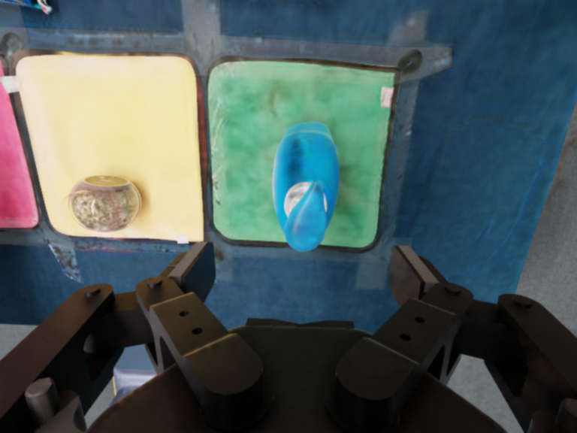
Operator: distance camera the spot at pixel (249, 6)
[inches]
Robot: About 16.8 in.
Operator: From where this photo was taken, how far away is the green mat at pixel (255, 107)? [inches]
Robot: About 18.3 in.
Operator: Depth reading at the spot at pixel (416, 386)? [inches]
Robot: About 2.6 in.
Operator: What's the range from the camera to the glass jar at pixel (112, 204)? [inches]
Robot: About 17.4 in.
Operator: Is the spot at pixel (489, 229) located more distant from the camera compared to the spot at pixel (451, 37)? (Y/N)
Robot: Y.
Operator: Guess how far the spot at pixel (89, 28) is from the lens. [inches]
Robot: About 17.5 in.
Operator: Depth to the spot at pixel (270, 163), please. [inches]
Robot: About 19.2 in.
